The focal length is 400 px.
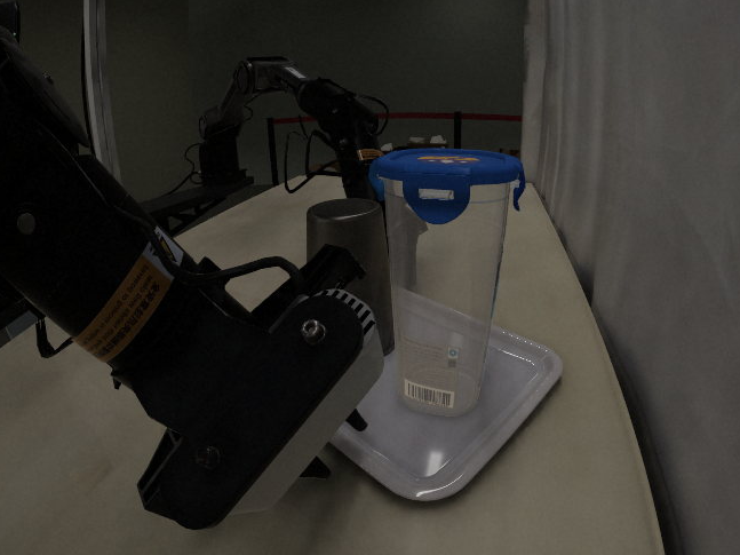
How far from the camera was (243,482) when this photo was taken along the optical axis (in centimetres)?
8.9

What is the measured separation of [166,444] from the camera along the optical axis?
174mm

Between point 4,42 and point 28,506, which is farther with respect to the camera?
point 28,506

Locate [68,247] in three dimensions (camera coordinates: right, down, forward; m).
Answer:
(-0.095, -0.009, 0.100)

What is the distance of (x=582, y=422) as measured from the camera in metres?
0.250

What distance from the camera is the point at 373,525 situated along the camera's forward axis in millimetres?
195

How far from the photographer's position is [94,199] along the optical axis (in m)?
0.108

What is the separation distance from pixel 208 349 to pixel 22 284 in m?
0.071

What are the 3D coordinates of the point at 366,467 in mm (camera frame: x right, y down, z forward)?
(-3, 114, 222)

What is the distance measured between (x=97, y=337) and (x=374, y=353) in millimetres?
95

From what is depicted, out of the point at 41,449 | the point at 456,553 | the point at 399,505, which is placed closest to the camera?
the point at 456,553

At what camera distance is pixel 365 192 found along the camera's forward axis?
0.441 m

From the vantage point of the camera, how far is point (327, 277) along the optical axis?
0.614 ft

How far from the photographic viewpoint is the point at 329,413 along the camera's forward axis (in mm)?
109

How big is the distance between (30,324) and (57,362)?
0.502 meters

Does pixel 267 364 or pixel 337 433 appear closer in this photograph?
pixel 267 364

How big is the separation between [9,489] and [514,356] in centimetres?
43.6
